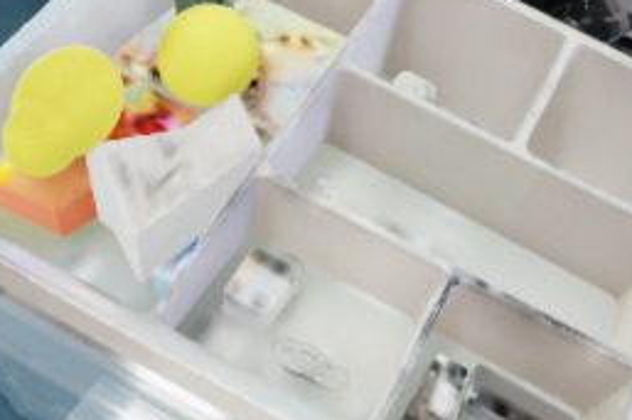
> Looking at the yellow ball located at (207, 70), how wide is it?
(A) 1.6 cm (B) 3.0 cm
B
> depth check: the yellow toy vs the yellow ball located at (207, 70), which is farther
(A) the yellow toy (B) the yellow ball
B
> Estimate depth: the small white block.
(A) 40.9 cm (B) 19.9 cm
B
